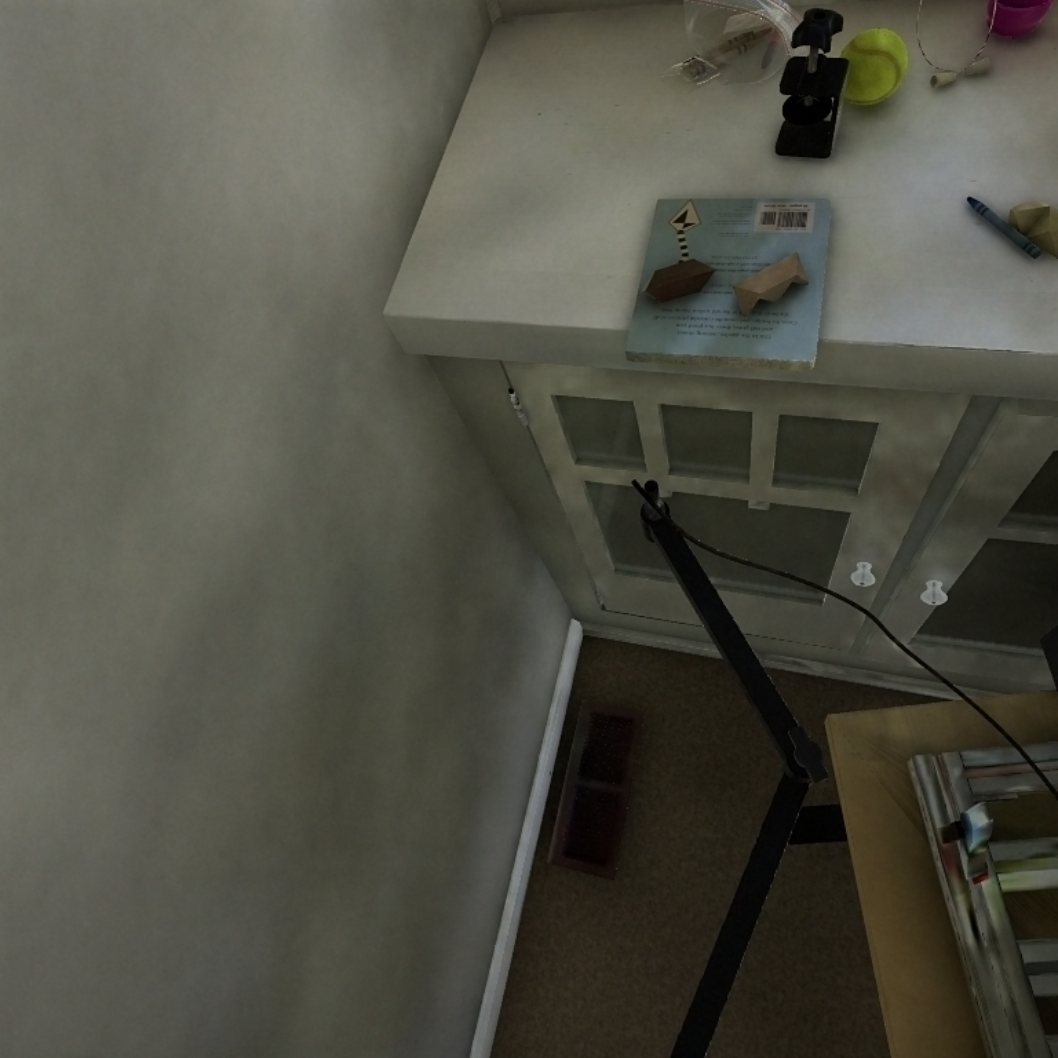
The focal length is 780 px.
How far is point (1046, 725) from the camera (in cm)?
71.3
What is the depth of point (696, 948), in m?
1.432
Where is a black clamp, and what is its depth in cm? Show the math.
Location: (817, 77)
Edges: (781, 78), (845, 89)
Span in pixels = sqrt((845 - 781)^2 + (89 - 78)^2) = 65 px
Real span: about 5.7 cm
Distance = focal length * real span / span in pixels = 780 * 5.7 / 65 = 68.4 cm
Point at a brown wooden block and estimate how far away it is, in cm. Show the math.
Location: (670, 285)
Edges: (642, 291), (716, 269)
Span in pixels = sqrt((716 - 642)^2 + (291 - 269)^2) = 77 px
Real span: about 6.6 cm
Distance = focal length * real span / span in pixels = 780 * 6.6 / 77 = 66.9 cm
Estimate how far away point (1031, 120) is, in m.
0.719
